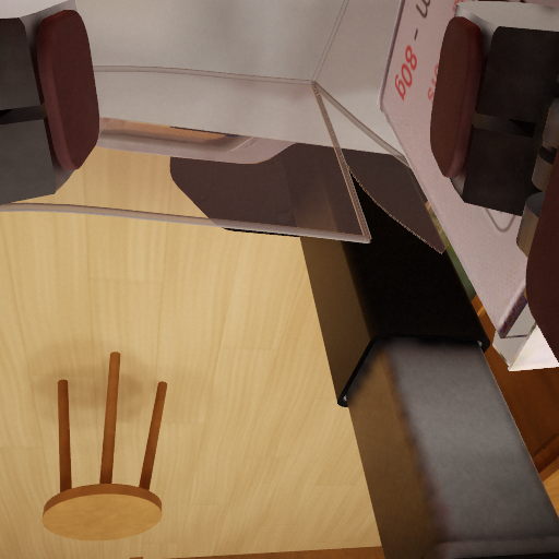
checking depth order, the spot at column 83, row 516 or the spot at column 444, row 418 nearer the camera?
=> The spot at column 444, row 418
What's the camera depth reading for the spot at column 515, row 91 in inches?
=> Roughly 4.0 in
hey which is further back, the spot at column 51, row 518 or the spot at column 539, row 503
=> The spot at column 51, row 518
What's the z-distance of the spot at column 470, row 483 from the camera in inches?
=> Roughly 19.6 in
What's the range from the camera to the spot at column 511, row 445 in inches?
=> Roughly 21.1 in
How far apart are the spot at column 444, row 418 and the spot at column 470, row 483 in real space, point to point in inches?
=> Roughly 2.5 in
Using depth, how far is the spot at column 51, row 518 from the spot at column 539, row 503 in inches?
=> Roughly 55.8 in
